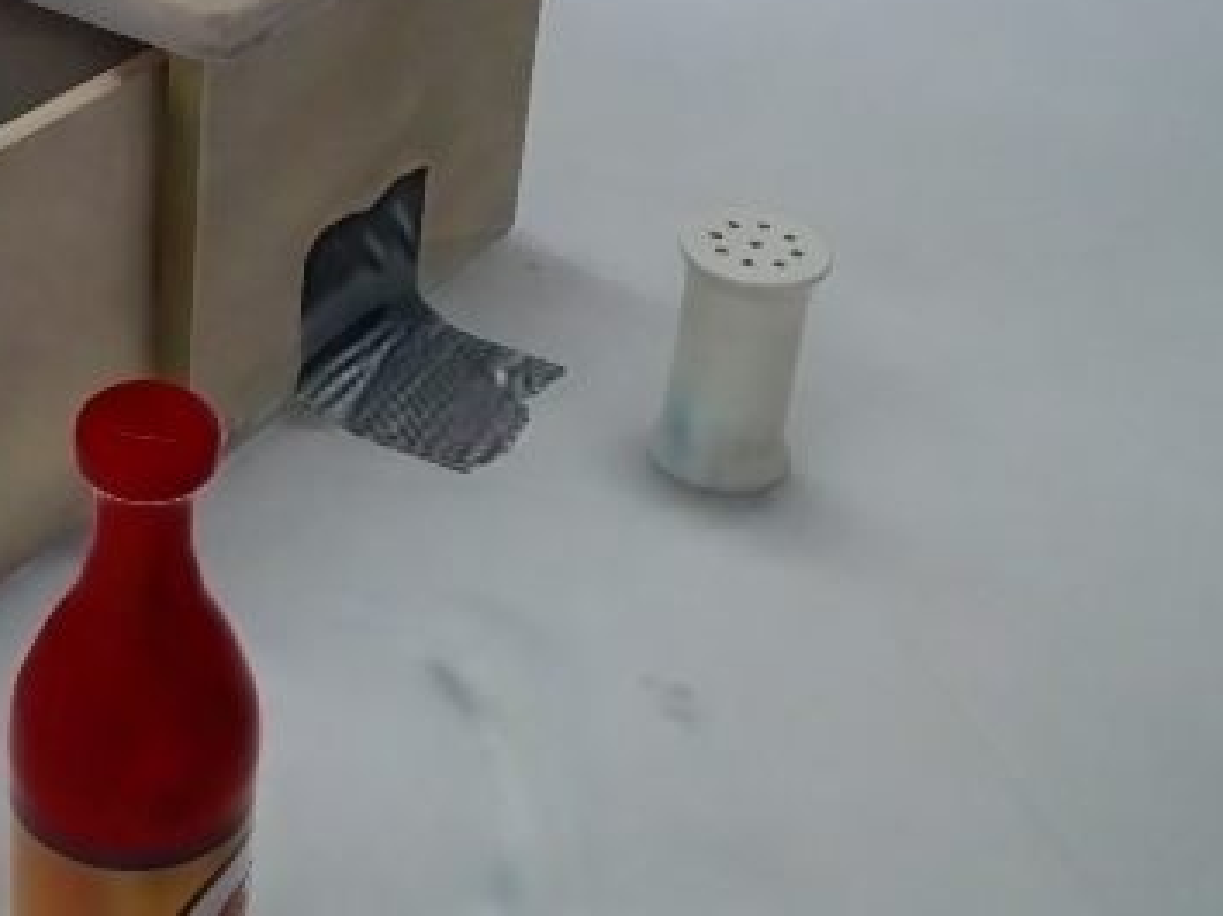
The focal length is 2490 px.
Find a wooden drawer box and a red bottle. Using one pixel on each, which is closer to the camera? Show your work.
Wooden drawer box: at (364, 57), depth ≈ 48.1 cm
Red bottle: at (112, 769), depth ≈ 30.9 cm
Compare the depths: 30.9 < 48.1
Closer to the camera: red bottle
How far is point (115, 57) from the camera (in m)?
0.458
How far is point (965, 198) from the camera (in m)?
0.607
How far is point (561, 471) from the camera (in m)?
0.493
